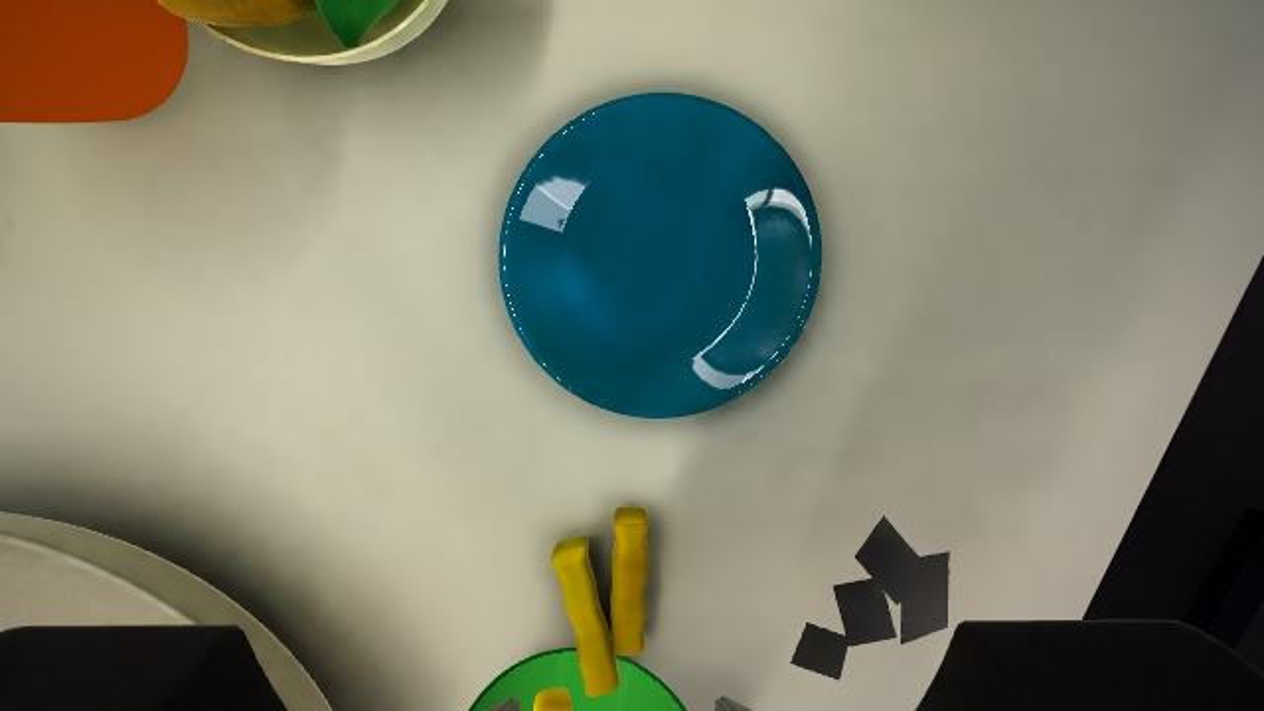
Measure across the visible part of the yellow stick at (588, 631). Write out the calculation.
Physical size ≈ 5.4 cm
Edges: (566, 539), (604, 694)
Apparent size = √((604 − 566)² + (694 − 539)²) = 160 px
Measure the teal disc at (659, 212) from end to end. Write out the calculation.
Physical size ≈ 9.8 cm
Edges: (659, 93), (659, 418)
Apparent size = 418 − 93 = 325 px
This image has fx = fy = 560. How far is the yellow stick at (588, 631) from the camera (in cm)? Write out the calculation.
Distance = focal length × physical size / apparent size = 560 × 5.4 / 160 = 18.9 cm
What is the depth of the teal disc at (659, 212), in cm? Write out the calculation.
Distance = focal length × physical size / apparent size = 560 × 9.8 / 325 = 16.9 cm
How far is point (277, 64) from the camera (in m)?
0.169
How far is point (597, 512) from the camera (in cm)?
19.7
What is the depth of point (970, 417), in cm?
19.4
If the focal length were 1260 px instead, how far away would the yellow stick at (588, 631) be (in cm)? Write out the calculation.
Distance = focal length × physical size / apparent size = 1260 × 5.4 / 160 = 42.5 cm
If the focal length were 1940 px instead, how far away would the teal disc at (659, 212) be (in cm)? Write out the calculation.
Distance = focal length × physical size / apparent size = 1940 × 9.8 / 325 = 58.5 cm
